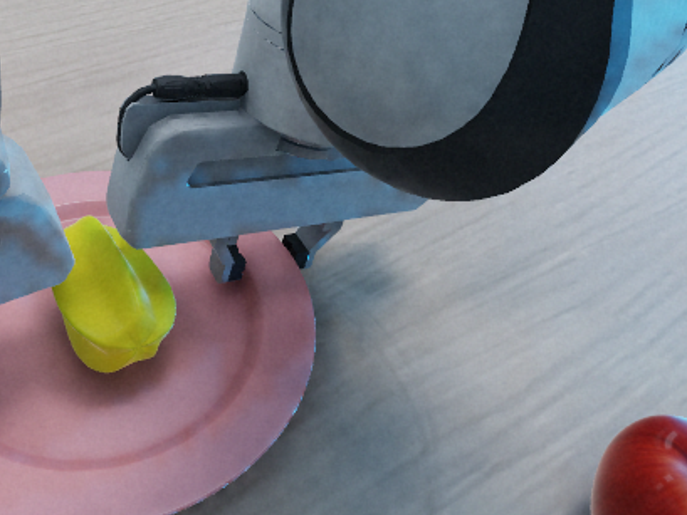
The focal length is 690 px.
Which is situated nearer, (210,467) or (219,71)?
(210,467)

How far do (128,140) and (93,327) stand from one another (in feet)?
0.31

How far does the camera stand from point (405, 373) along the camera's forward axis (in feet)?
1.39

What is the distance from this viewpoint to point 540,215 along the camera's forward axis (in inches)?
21.64

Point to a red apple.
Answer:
[686,475]

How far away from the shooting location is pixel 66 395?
346 mm

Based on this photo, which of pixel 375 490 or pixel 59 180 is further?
pixel 59 180

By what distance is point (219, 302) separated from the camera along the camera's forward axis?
40.7cm

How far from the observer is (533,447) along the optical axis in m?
0.41

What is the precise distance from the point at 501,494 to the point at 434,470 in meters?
0.04

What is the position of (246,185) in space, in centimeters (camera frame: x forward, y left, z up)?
(34.9, 5.0, 3.7)

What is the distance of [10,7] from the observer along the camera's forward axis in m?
0.62

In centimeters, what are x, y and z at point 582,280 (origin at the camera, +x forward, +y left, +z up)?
(50.9, -15.9, -1.4)

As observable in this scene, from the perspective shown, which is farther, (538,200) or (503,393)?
(538,200)

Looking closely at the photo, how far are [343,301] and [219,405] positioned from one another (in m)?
0.12

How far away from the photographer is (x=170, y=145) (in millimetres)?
306

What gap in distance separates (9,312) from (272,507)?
0.18 metres

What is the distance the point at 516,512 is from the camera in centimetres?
38.0
